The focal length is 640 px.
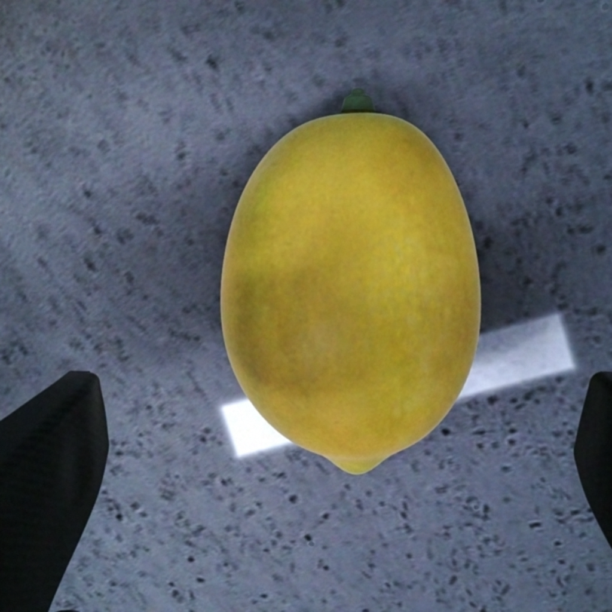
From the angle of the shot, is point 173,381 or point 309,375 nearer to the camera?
point 309,375

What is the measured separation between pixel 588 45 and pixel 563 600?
0.540ft

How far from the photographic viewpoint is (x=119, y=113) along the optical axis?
19.4 cm

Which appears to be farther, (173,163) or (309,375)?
(173,163)

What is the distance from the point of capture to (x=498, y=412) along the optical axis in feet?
0.631

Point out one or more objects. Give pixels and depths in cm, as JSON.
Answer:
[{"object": "yellow lemon", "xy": [348, 222], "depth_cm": 13.2}]

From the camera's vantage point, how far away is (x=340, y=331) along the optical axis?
0.133m

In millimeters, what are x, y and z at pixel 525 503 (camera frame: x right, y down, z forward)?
(67, 61, 195)

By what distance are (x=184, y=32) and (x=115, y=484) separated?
14.5cm

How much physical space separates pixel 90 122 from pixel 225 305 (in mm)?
87

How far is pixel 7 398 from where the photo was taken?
0.697ft

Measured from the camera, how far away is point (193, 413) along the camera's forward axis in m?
0.205

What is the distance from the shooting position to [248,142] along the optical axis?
0.624 ft

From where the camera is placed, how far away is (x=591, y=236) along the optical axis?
182 mm

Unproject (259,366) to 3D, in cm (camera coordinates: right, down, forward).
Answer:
(-1.0, 1.3, 14.1)

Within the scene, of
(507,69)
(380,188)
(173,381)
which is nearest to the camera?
(380,188)

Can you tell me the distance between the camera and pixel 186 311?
20.0cm

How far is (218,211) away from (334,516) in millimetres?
103
